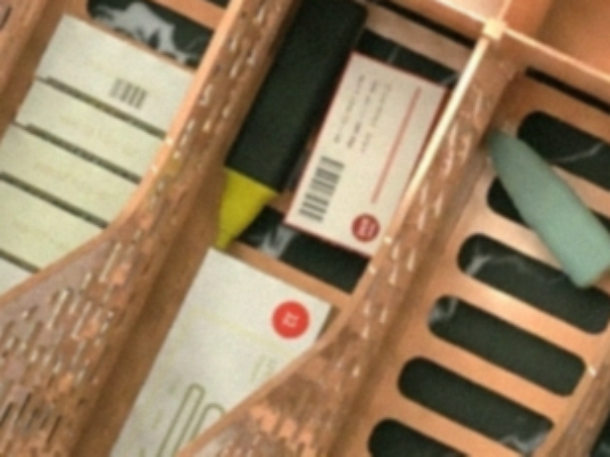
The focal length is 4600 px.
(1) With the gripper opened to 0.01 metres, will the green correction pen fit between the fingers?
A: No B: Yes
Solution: A: No
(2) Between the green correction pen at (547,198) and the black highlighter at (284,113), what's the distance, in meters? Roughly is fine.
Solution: 0.1 metres.
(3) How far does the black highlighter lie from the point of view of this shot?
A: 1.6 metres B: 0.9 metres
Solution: A: 1.6 metres
